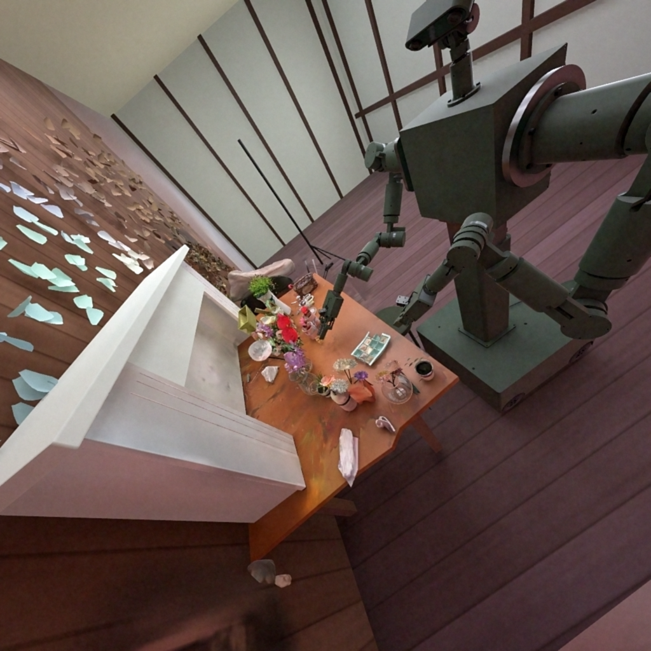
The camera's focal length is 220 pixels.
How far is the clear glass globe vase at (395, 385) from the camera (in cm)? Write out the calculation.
Real size: about 13.2 cm
Edges: (384, 366), (406, 401)
Size in the image = sqrt((406 - 384)^2 + (401 - 366)^2) = 41 px
Depth = focal length * real size / size in the image = 220 * 13.2 / 41 = 70.8 cm
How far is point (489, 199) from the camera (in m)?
0.560
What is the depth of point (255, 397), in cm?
111.6
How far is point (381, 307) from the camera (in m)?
2.078
